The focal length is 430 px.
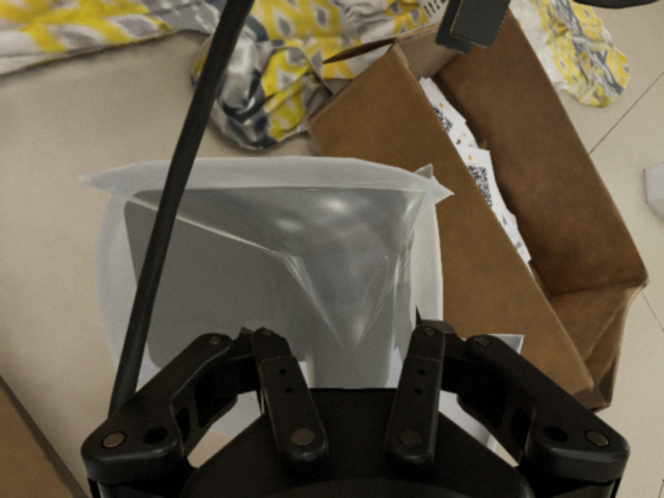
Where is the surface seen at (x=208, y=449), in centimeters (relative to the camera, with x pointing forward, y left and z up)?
(42.1, 12.1, -19.6)

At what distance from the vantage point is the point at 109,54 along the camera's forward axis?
0.472 m

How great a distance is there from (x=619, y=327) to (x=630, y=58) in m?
1.263

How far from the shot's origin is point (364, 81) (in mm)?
492

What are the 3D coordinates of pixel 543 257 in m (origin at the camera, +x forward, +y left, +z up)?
(0.775, -0.380, -0.016)

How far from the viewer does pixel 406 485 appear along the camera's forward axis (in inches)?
2.79

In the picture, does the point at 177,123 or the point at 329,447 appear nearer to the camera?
the point at 329,447

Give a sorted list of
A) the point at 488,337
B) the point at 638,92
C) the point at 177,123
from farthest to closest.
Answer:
the point at 638,92
the point at 177,123
the point at 488,337

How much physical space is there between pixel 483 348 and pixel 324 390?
5.7cm

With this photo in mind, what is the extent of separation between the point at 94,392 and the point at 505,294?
0.437 metres

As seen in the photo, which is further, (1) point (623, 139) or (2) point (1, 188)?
(1) point (623, 139)

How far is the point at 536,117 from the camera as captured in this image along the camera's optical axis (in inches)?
26.51

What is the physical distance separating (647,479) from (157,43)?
110.8 centimetres

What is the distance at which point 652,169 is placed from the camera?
120.8 cm

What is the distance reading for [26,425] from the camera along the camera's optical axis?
0.305 meters

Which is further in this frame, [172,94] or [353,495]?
[172,94]

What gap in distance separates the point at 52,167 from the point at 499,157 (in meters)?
0.647

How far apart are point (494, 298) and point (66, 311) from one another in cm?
44.9

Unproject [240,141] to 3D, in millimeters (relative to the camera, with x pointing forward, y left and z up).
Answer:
(514, 110, 128)

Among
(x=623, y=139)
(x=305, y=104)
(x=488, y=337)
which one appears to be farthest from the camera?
(x=623, y=139)

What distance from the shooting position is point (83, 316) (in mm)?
394

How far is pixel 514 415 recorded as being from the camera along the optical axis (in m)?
0.134

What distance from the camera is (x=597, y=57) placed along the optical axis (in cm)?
125.8
